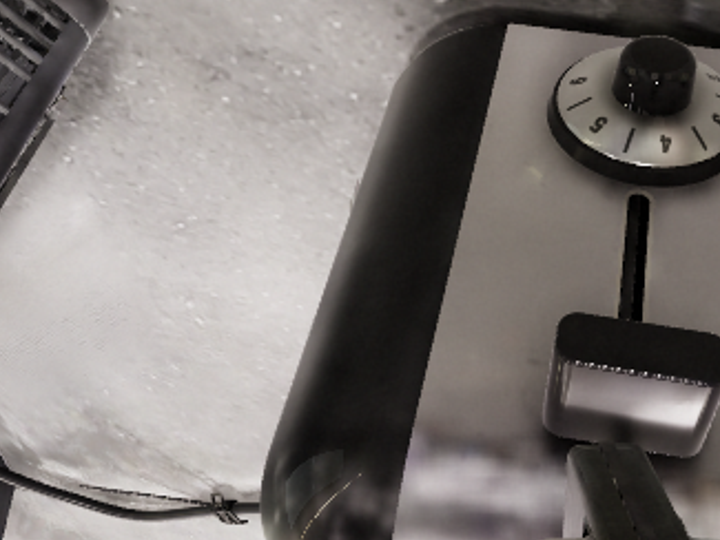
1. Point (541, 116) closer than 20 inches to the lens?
yes
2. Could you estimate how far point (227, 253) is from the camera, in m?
0.432
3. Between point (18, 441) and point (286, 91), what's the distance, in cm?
34.6
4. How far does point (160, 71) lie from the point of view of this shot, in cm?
36.4
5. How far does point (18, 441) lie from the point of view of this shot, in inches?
24.0
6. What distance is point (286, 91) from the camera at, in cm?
35.6
